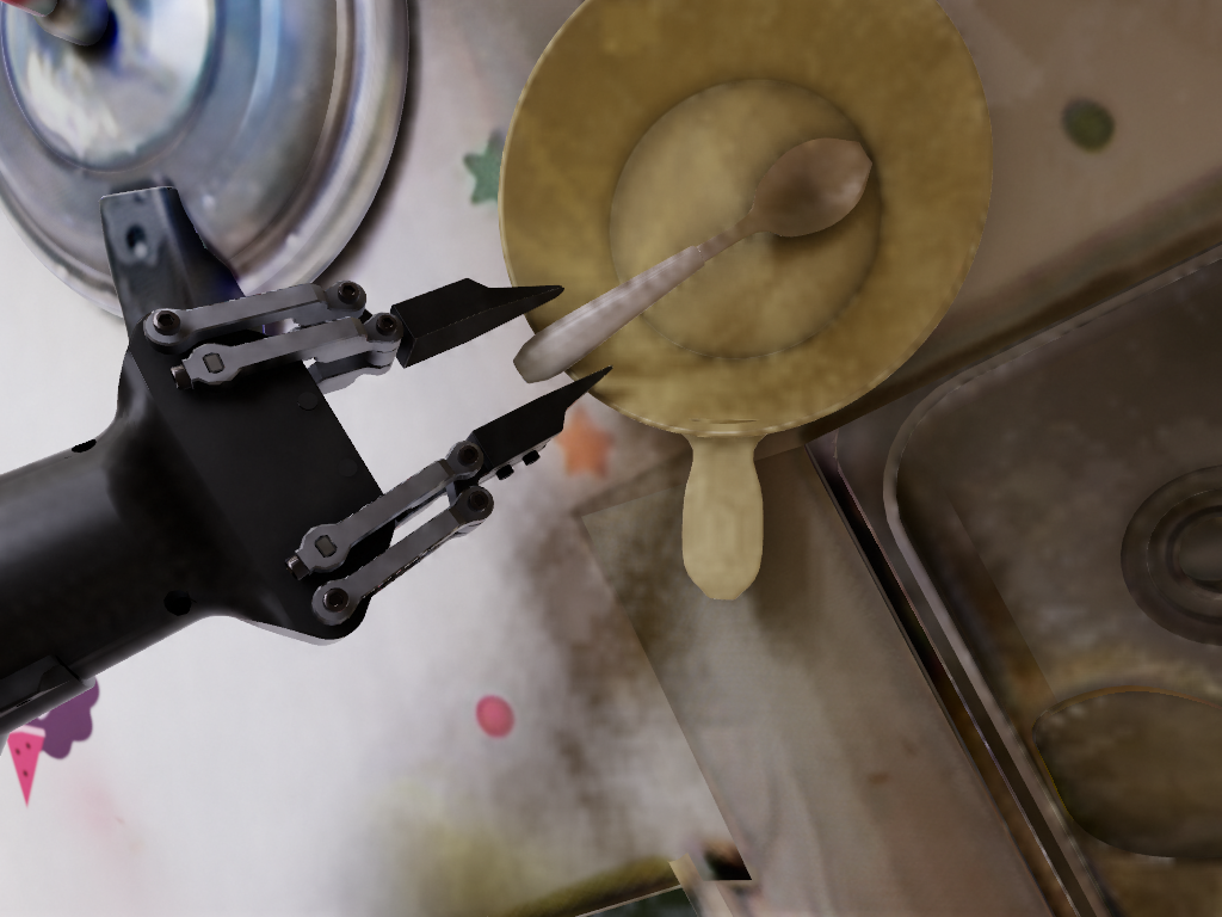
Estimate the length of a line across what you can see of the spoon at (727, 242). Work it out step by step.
Real size ≈ 14.7 cm
Edges: (523, 379), (865, 151)
Size in the image = √((865 - 523)² + (379 - 151)²) = 411 px
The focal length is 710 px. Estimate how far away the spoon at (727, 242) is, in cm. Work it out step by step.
Depth = focal length · real size / size in the image = 710 · 14.7 / 411 = 25.4 cm
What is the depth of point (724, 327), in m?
0.276
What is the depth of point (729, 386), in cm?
26.2
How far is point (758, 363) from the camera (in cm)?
27.1
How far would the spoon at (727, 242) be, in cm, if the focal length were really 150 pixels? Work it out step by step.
Depth = focal length · real size / size in the image = 150 · 14.7 / 411 = 5.4 cm
